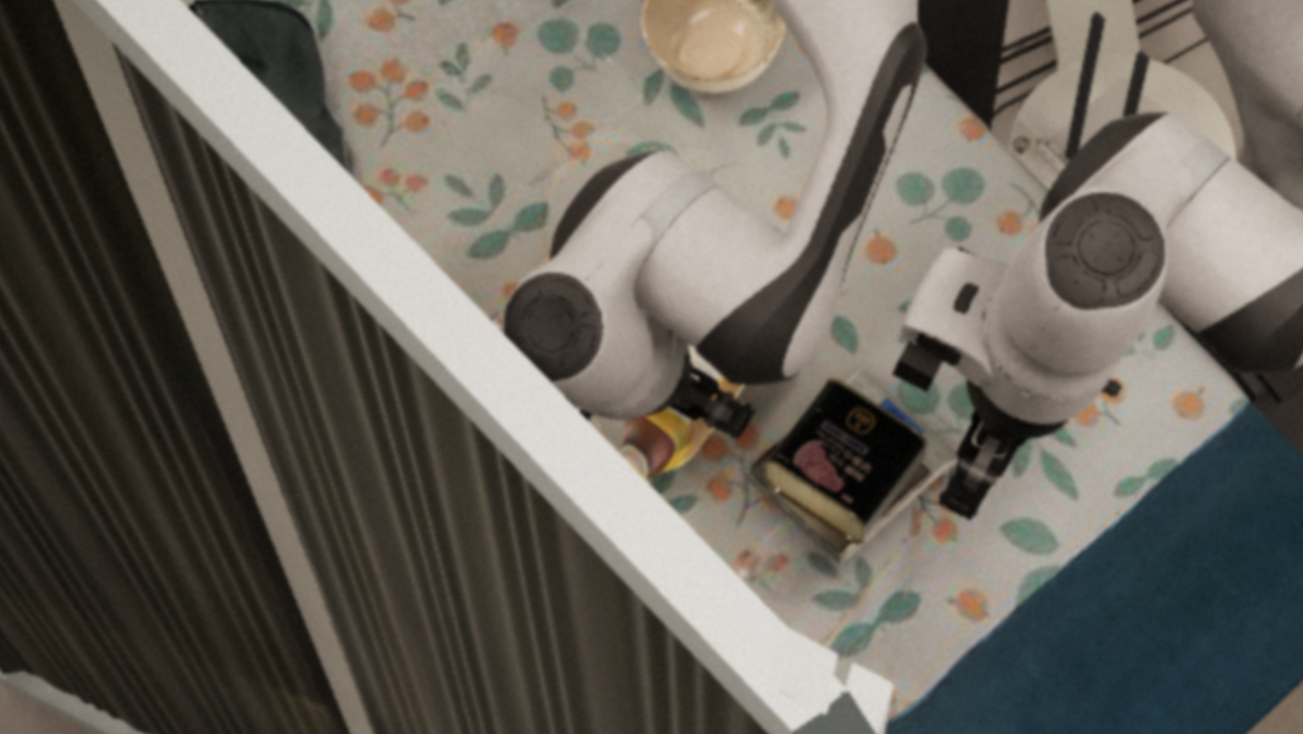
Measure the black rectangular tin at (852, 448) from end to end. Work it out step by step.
Physical size ~ 10.1 cm
Endpoints: (805, 512), (882, 409)
Size in pixels = sqrt((882 - 805)**2 + (512 - 409)**2) = 129 px
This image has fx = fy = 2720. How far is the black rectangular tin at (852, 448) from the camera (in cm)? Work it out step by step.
Depth = focal length * physical size / size in pixels = 2720 * 10.1 / 129 = 213.0 cm
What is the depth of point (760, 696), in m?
0.934
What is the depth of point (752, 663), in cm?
93.9
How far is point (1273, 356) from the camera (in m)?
1.615
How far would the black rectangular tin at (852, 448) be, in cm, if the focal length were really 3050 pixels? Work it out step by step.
Depth = focal length * physical size / size in pixels = 3050 * 10.1 / 129 = 238.8 cm
